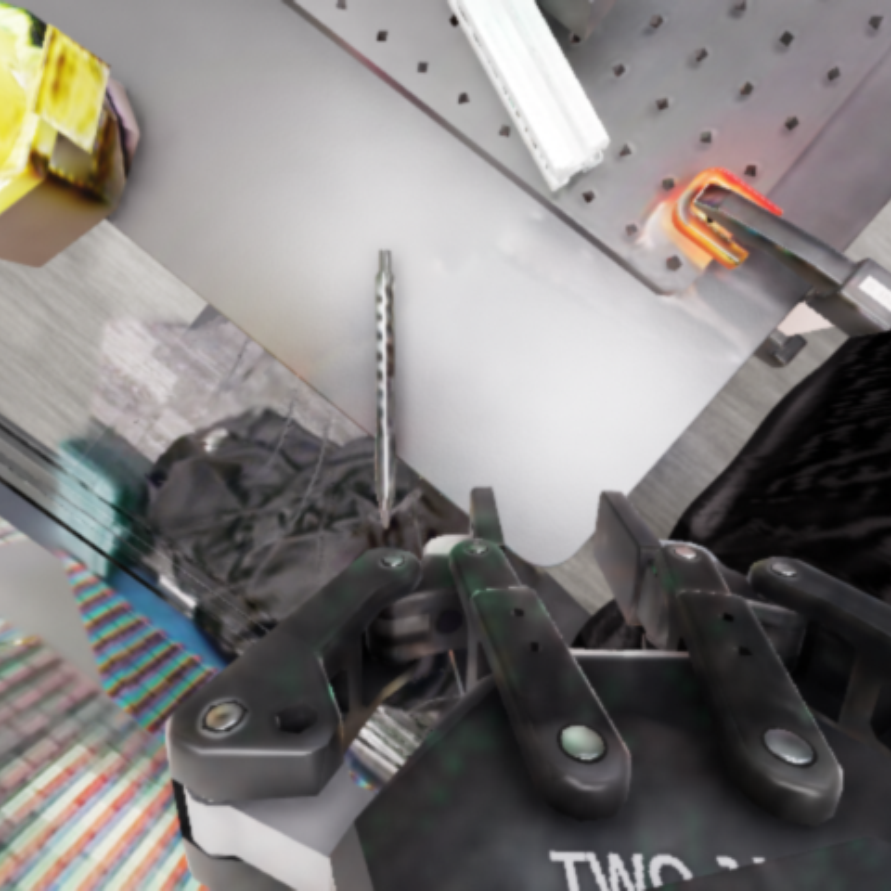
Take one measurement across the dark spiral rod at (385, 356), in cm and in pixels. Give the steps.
Physical span: about 14.5 cm
Edge pixels: (385, 248), (385, 529)
Span in pixels = 529 - 248 = 281 px
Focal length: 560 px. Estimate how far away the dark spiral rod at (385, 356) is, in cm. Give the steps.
Depth = focal length * physical span / span in pixels = 560 * 14.5 / 281 = 28.9 cm
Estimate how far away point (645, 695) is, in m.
0.086
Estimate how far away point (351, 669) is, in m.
0.101
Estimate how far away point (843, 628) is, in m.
0.103
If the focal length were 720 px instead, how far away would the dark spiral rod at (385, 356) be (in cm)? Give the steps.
Depth = focal length * physical span / span in pixels = 720 * 14.5 / 281 = 37.2 cm
